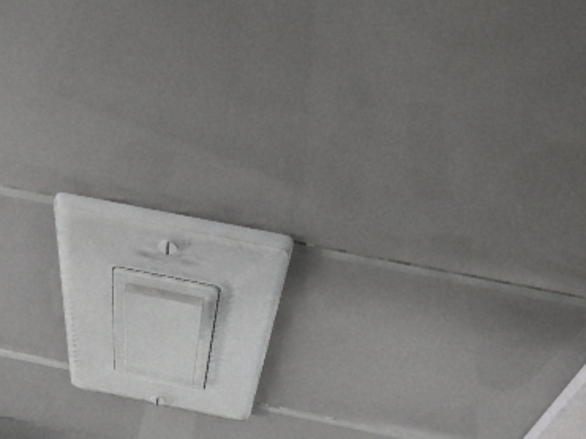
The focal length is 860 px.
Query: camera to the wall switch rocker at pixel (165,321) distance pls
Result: 272 millimetres
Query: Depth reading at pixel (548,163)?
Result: 217 millimetres
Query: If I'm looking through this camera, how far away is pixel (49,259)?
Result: 275 millimetres
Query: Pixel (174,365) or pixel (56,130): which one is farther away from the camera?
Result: pixel (174,365)
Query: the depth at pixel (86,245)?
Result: 251 millimetres
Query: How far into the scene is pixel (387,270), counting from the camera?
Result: 258 millimetres
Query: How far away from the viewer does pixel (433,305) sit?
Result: 269 millimetres
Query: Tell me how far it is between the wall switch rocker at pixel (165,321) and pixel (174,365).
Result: 30 millimetres
